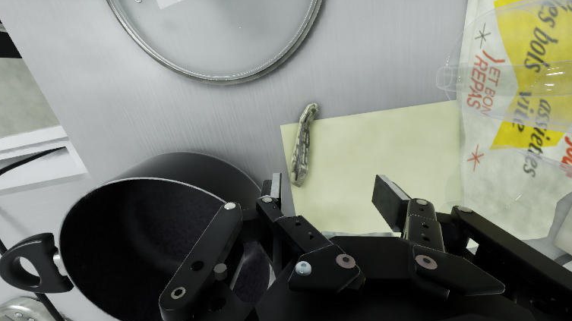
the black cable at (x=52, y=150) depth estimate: 477 mm
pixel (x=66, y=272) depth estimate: 258 mm
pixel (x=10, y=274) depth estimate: 255 mm
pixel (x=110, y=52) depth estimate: 268 mm
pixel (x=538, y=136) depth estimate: 300 mm
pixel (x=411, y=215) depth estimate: 99 mm
